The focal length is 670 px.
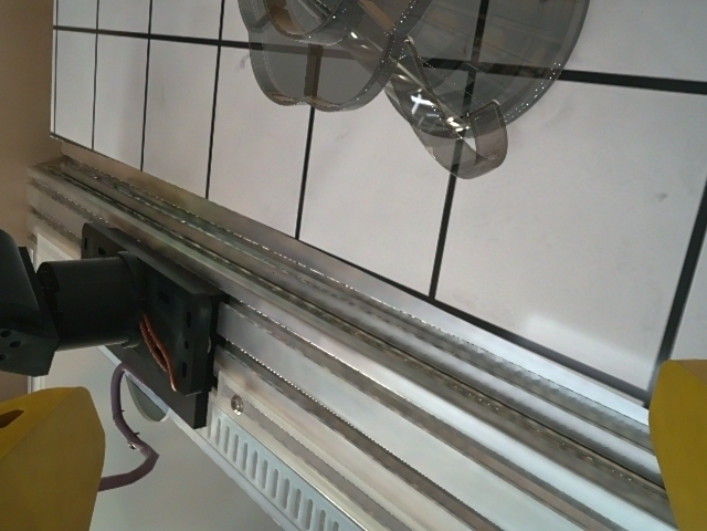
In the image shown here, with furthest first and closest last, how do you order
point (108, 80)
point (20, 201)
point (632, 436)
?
point (20, 201)
point (108, 80)
point (632, 436)

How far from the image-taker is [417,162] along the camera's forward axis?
0.298 meters

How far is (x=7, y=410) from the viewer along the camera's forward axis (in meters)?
0.086

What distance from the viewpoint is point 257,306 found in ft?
1.313

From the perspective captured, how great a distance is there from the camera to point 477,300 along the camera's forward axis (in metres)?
0.279

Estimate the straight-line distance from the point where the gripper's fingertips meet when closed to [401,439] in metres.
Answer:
0.228

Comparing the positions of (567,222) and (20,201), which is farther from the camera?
(20,201)

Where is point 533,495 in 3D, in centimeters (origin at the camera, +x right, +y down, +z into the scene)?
(7.0, 9.0, 26.7)

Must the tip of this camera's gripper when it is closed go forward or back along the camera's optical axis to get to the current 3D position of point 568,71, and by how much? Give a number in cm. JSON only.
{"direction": "forward", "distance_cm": 14.2}

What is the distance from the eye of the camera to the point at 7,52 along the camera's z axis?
2.207 ft

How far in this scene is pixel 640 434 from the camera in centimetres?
26.1

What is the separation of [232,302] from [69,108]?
11.97 inches

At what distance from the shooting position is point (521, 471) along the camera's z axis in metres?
0.280

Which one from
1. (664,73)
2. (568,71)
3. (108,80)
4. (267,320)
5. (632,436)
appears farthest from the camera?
(108,80)

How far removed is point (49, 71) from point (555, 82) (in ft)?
2.040

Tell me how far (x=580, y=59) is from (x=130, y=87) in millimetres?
375

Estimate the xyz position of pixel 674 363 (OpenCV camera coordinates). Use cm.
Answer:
(4.2, 1.3, 9.1)

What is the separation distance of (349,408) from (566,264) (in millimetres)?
145

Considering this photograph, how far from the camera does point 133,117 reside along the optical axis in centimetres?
51.1

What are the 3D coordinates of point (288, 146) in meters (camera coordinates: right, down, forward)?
(-0.035, -0.065, 0.366)

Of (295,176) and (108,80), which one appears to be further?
(108,80)

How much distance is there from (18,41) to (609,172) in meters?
0.649

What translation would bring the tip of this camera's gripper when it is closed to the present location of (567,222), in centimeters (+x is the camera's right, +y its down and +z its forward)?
(7.5, -3.5, 14.7)

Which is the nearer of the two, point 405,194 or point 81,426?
point 81,426

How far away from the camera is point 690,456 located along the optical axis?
8.8 centimetres

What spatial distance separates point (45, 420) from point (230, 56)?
353 mm

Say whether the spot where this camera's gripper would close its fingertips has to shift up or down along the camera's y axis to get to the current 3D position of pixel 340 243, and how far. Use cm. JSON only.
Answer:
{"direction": "up", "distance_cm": 3.0}
